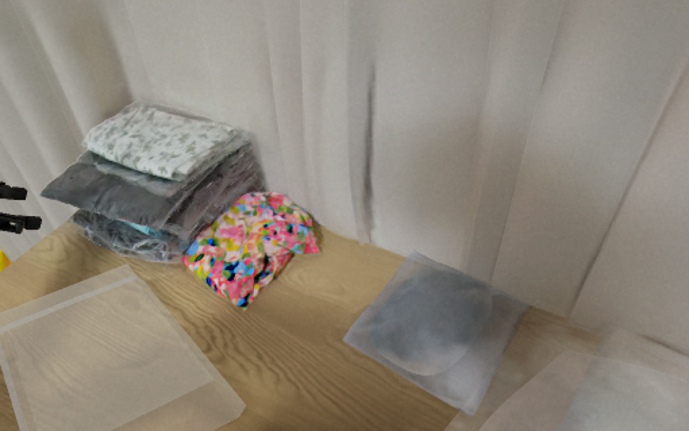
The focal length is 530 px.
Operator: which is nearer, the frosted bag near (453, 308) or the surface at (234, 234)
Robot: the frosted bag near (453, 308)
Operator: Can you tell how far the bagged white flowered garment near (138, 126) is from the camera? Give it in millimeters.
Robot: about 952 mm
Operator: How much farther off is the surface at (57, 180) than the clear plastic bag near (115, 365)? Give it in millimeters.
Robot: about 176 mm
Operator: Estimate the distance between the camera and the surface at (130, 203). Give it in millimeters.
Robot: about 843 mm
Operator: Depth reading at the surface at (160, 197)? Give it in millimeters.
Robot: about 838 mm
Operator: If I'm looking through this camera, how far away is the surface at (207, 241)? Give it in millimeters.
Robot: about 914 mm
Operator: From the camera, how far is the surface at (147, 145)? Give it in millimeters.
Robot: about 904 mm
